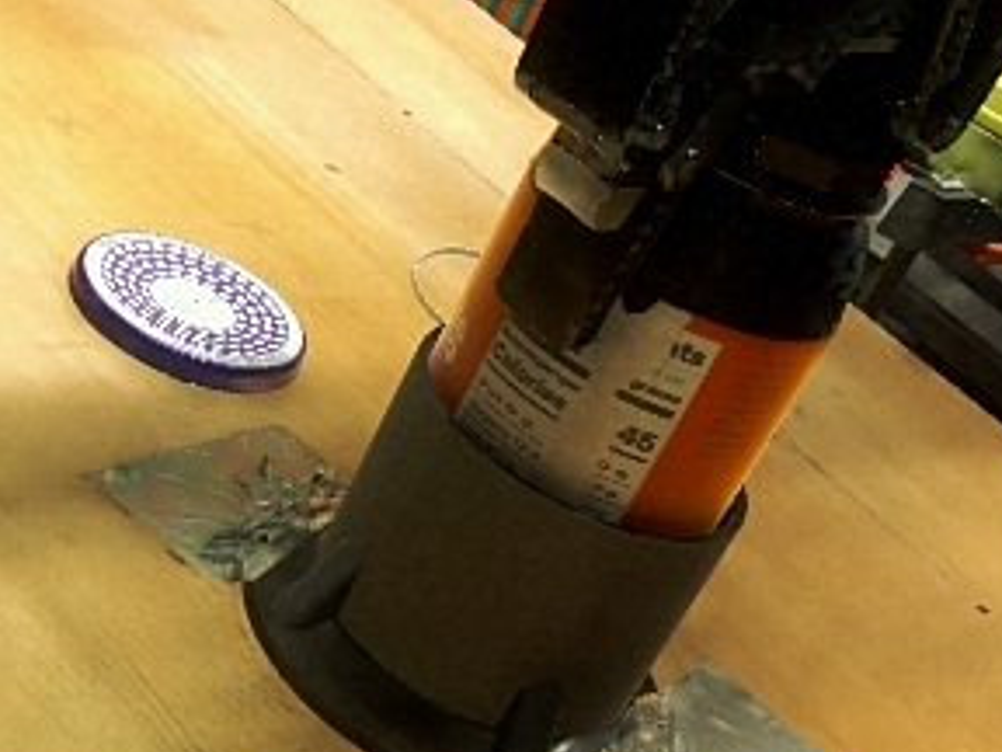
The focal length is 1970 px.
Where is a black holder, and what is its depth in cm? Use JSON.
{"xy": [454, 604], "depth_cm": 40.6}
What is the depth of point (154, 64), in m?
0.68
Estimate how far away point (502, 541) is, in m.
0.40
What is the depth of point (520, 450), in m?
0.39
